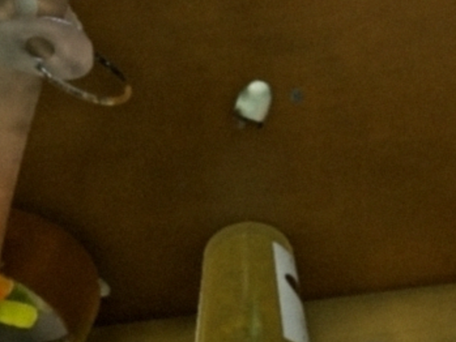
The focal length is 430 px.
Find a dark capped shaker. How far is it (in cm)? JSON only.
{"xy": [271, 323], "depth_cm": 14.5}
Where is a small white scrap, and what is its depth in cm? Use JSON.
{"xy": [255, 101], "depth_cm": 16.3}
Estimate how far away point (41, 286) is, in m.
0.158
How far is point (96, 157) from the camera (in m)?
0.177
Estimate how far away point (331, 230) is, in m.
0.200
